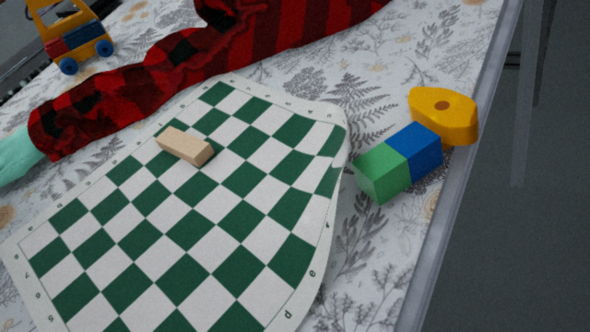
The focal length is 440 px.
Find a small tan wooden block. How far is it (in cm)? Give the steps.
Pixel: (204, 150)
Opposite edges: (178, 157), (190, 134)
Apparent size = √((190 − 178)² + (157 − 134)²) = 26 px
True size ≈ 2.8 cm
Distance = focal length × true size ÷ apparent size = 440 × 2.8 ÷ 26 = 47.4 cm
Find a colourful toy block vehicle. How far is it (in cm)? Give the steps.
Pixel: (76, 43)
Opposite edges: (42, 41), (94, 14)
Apparent size = √((94 − 42)² + (41 − 14)²) = 59 px
True size ≈ 9.2 cm
Distance = focal length × true size ÷ apparent size = 440 × 9.2 ÷ 59 = 68.6 cm
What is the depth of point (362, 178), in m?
0.372
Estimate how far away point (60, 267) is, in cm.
43.3
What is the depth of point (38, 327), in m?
0.391
